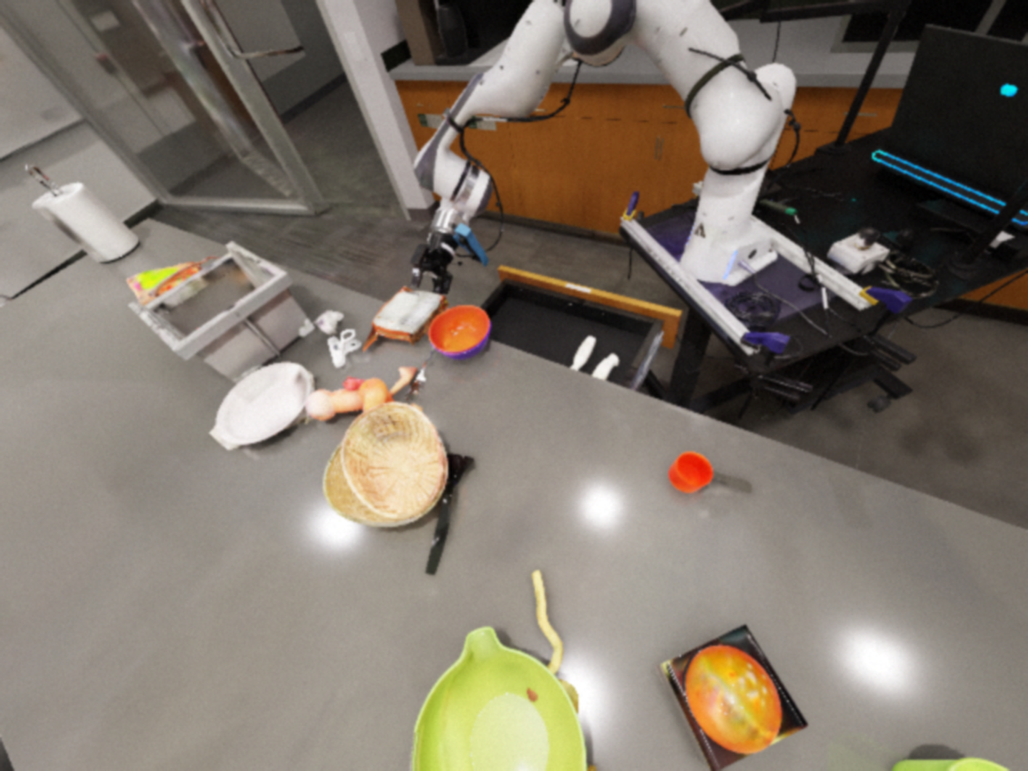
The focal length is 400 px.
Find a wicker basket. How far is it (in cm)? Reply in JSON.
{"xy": [394, 466], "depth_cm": 73.7}
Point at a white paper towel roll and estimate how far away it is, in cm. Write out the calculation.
Position in the image: (69, 214)
Edges: (71, 239), (103, 204)
Span in pixels = √((103 - 71)² + (239 - 204)²) = 47 px
True span ≈ 15.9 cm
Depth = focal length × true span / span in pixels = 400 × 15.9 / 47 = 135.3 cm
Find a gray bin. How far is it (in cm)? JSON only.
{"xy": [256, 317], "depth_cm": 90.6}
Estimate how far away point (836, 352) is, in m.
1.524
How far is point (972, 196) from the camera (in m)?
0.923
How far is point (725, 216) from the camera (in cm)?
84.5
